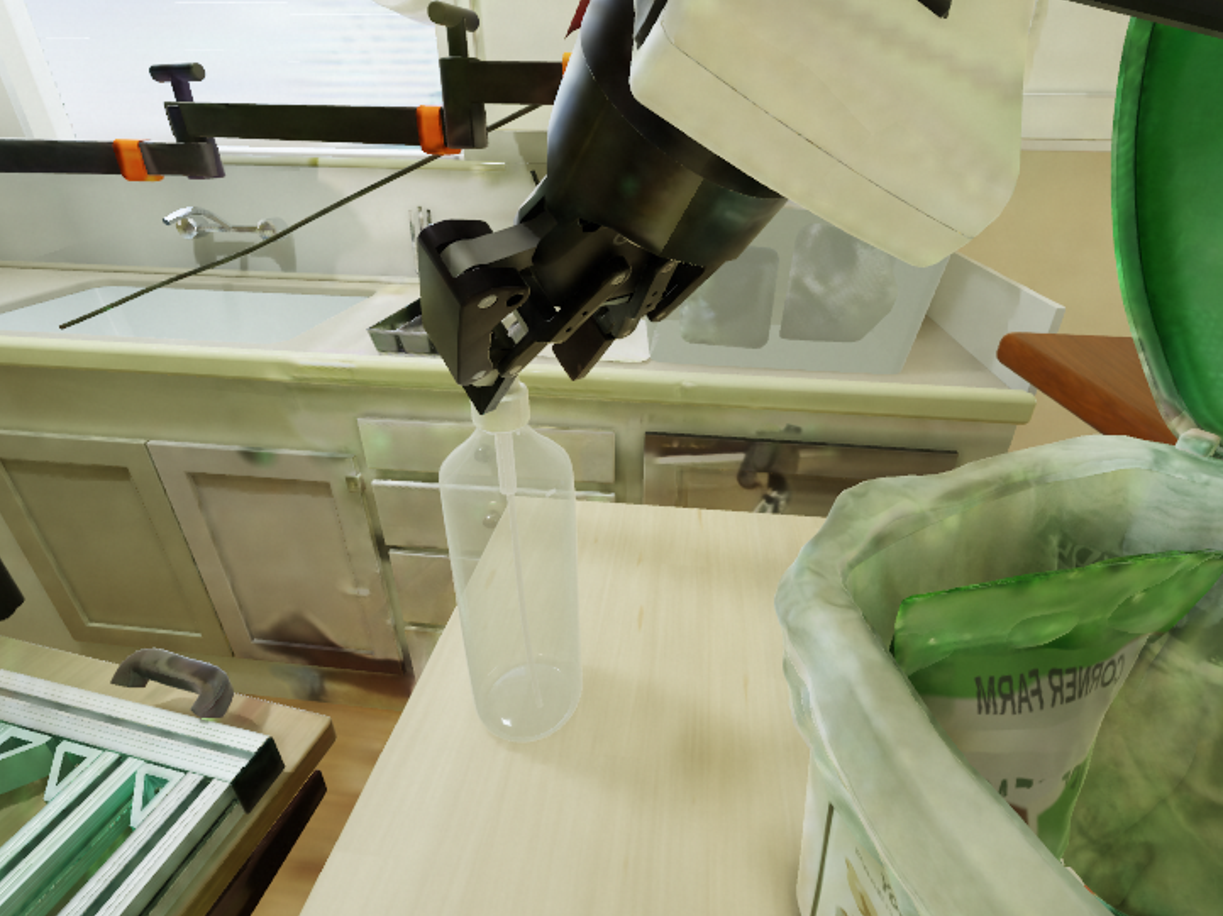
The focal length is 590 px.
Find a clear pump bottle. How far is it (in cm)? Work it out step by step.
Pixel: (500, 600)
Endpoints: (454, 588), (577, 577)
Span in pixels = √((577 - 454)² + (588 - 577)²) = 123 px
Physical span ≈ 6.8 cm
Distance = focal length × physical span / span in pixels = 590 × 6.8 / 123 = 32.6 cm
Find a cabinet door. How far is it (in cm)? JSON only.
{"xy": [75, 542], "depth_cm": 123.3}
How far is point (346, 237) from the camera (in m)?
1.38
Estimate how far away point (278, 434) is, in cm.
105.3
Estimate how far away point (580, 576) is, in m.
0.51
